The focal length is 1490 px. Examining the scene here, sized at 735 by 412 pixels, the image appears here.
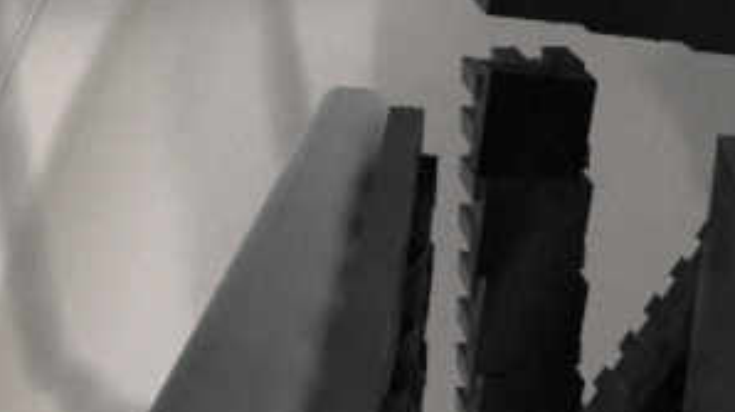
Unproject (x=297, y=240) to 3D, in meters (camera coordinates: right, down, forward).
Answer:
(-0.003, 0.002, 0.066)

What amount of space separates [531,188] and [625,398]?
2.1cm

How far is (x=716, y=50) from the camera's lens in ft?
0.289

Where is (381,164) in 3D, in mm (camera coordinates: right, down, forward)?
(1, -2, 77)

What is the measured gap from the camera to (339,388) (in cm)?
5.6

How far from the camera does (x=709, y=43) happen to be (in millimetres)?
88

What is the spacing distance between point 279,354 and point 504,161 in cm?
3.4

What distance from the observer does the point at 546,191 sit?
89mm

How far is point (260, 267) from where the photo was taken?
0.064m

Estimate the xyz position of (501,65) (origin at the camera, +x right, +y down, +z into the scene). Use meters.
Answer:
(0.008, -0.008, 0.088)

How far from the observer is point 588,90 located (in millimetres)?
87

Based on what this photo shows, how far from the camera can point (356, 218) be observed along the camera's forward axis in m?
0.071

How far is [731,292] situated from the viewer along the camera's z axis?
7.7 centimetres

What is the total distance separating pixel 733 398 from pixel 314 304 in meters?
0.025

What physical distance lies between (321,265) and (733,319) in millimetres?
24

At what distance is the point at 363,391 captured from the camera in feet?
0.184
